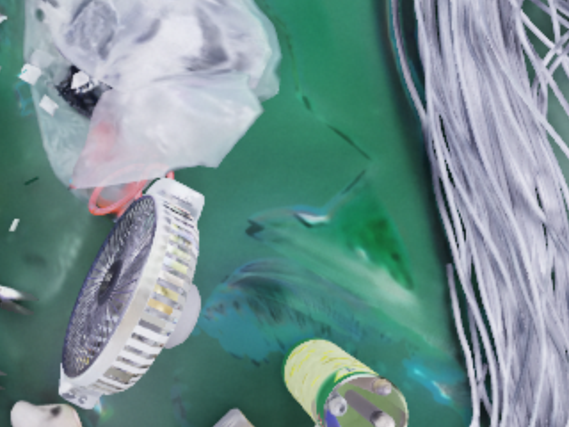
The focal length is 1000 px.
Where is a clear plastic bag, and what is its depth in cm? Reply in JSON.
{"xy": [184, 45], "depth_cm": 94.2}
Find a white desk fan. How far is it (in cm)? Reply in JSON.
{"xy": [128, 310], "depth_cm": 74.3}
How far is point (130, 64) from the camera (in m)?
0.911
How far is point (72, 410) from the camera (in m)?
0.939
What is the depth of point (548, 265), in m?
0.948
